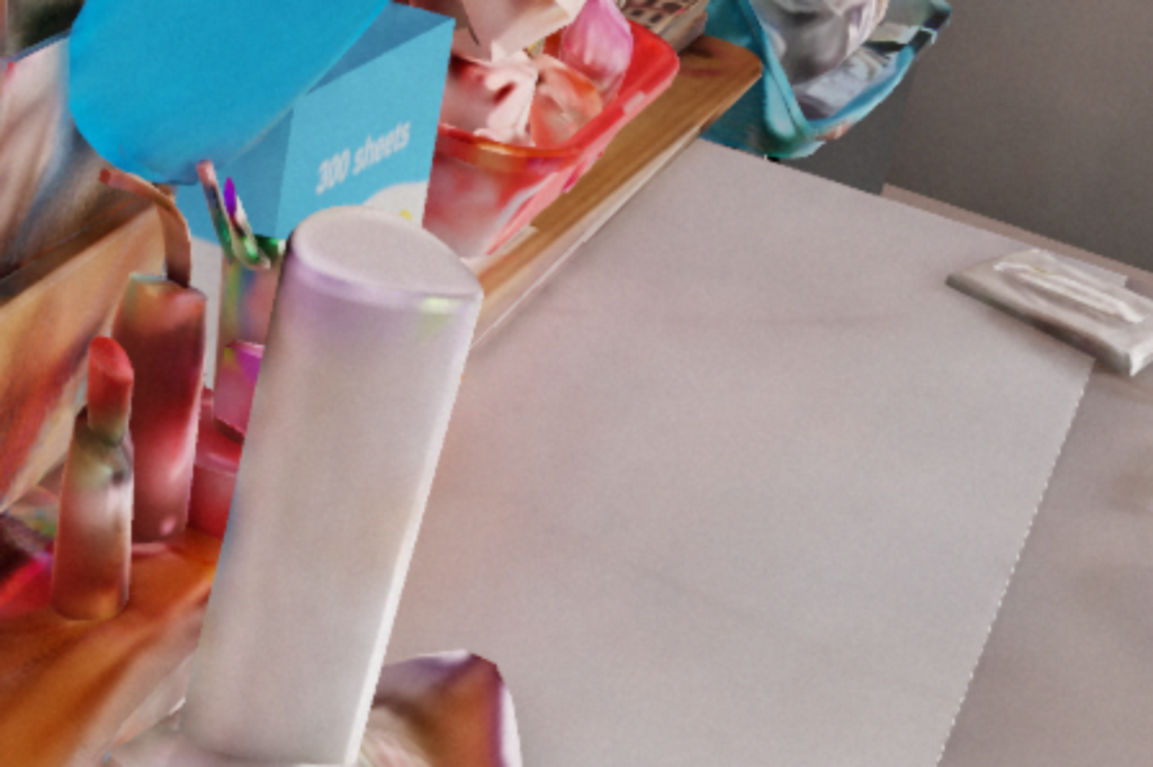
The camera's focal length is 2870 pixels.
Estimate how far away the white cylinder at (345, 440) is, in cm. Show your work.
Real size ≈ 18.5 cm
Edge pixels: (274, 761), (396, 213)
Apparent size = √((396 - 274)² + (761 - 213)²) = 561 px
Distance = focal length · real size / apparent size = 2870 · 18.5 / 561 = 94.6 cm
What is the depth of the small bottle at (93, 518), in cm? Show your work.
Real size ≈ 10.0 cm
Edge pixels: (87, 620), (104, 337)
Apparent size = √((104 - 87)² + (620 - 337)²) = 284 px
Distance = focal length · real size / apparent size = 2870 · 10.0 / 284 = 101.1 cm
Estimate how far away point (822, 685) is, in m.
1.137
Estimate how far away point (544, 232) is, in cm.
147.0
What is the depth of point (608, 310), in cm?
141.9
